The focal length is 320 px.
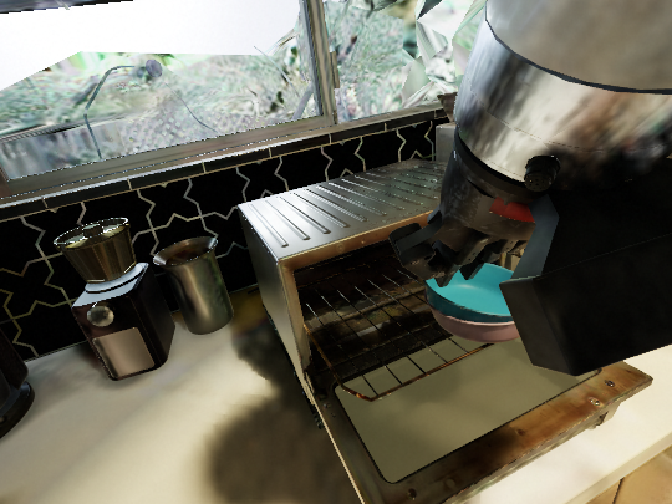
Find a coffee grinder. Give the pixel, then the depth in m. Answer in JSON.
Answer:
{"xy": [112, 288], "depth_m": 0.543}

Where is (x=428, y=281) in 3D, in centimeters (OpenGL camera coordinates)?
(10.6, -3.5, -40.3)

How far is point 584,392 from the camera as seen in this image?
0.390 m

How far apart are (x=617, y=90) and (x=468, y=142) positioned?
0.055 meters

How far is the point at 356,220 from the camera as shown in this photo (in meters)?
0.441

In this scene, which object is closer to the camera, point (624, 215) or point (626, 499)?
point (624, 215)

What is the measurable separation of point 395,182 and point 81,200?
620mm

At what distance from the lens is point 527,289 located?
12.6cm

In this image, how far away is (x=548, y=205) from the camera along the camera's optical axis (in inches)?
5.71

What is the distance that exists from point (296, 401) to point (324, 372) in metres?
0.093

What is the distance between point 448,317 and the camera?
0.348 m

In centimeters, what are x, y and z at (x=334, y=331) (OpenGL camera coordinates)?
(-1.0, -12.8, -53.0)

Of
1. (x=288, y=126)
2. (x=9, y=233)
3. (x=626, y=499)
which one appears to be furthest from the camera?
(x=288, y=126)

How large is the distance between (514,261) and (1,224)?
3.014ft

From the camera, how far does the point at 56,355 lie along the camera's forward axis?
0.666 m

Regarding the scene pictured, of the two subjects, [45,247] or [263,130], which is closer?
[45,247]

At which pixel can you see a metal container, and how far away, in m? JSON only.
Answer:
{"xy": [198, 278], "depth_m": 0.621}

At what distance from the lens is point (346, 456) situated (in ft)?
1.129

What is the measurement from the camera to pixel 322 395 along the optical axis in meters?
0.415
